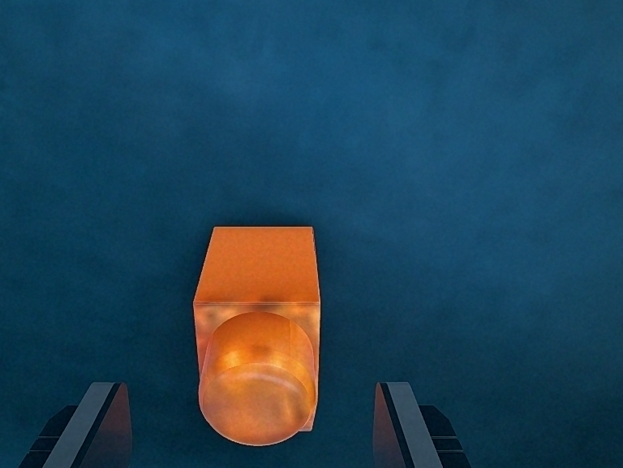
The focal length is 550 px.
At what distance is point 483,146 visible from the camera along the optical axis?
156 millimetres

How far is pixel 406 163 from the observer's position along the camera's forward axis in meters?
0.16

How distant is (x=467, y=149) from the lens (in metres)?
0.16

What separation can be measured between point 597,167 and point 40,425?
0.661 feet

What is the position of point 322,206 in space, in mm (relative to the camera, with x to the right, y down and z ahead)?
(3, -8, 162)

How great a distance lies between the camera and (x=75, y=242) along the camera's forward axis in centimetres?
16.4

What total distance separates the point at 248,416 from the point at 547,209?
0.346 ft

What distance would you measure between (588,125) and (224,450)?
0.16 m

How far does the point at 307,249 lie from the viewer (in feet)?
0.49

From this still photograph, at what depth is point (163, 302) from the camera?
6.87 inches

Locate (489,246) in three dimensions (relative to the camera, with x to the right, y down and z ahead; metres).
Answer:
(0.053, 0.004, 0.170)

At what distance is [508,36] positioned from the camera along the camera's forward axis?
14.3 cm

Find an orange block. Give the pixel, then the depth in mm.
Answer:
(241, 360), 114 mm

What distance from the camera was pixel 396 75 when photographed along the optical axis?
0.480 feet

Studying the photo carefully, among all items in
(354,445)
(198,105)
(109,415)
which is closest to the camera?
(109,415)

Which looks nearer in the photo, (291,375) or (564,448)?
(291,375)

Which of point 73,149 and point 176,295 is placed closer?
point 73,149

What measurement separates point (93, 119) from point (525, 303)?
141mm
